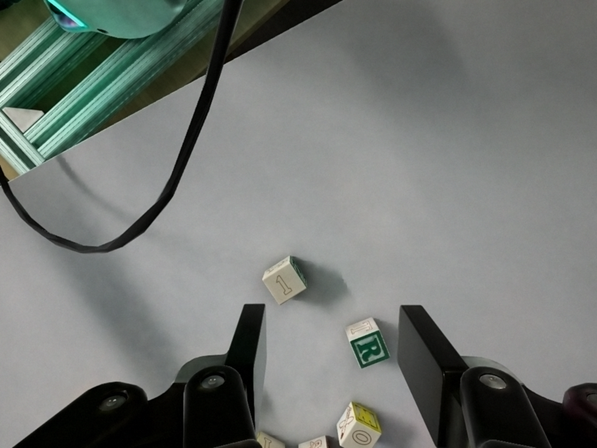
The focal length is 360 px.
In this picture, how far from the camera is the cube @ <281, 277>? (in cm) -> 32 cm
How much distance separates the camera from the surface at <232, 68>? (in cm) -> 33 cm
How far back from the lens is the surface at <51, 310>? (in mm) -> 356 mm
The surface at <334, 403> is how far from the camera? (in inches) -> 15 in
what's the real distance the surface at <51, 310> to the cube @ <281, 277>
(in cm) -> 24 cm
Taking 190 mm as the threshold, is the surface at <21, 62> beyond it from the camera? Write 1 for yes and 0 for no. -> 1
